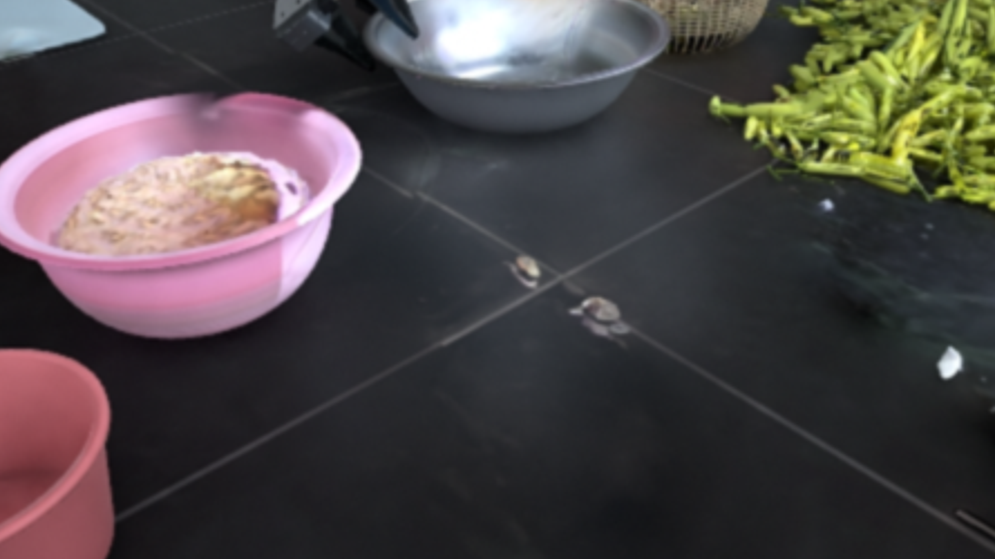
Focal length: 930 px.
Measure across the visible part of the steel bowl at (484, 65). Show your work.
Actual size: about 23.3 cm
Edge pixels: (375, 57), (656, 57)
Size in pixels = 656 - 375 = 281 px
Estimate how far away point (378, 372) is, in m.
0.550
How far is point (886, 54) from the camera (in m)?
0.837
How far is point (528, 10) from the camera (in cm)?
94.9
